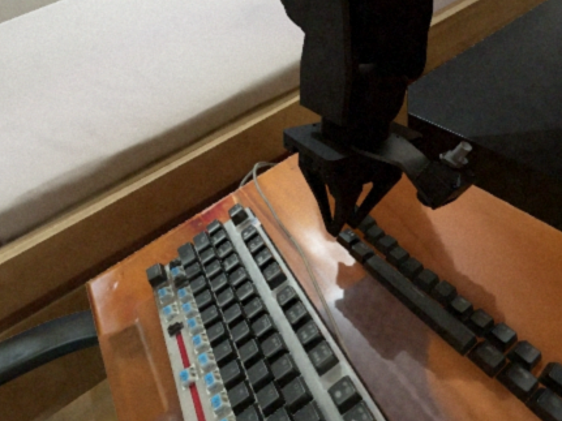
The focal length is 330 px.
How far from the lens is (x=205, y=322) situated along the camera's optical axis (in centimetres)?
28.6

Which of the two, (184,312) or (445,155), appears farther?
(184,312)

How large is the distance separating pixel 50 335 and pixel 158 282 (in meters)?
0.174

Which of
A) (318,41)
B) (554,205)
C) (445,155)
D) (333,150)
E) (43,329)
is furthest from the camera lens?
(43,329)

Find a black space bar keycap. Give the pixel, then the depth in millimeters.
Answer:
[408, 295], 272 millimeters

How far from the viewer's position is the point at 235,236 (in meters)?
0.355

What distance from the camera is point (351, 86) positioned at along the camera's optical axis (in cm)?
20.8

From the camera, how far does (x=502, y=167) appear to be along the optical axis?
0.416 metres

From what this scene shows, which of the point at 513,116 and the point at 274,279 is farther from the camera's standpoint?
the point at 513,116

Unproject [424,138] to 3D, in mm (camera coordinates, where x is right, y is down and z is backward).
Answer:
(240, -117, -525)

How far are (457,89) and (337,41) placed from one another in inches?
17.08

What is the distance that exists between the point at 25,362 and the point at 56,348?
0.095 ft

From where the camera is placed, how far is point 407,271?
0.955 feet

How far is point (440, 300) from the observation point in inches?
10.49

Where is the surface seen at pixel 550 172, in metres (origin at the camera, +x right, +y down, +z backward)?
(0.330, -0.046, -0.364)

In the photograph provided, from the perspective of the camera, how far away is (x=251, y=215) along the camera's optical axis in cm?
36.4

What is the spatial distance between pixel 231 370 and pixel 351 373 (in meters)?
0.092

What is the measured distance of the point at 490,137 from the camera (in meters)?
0.434
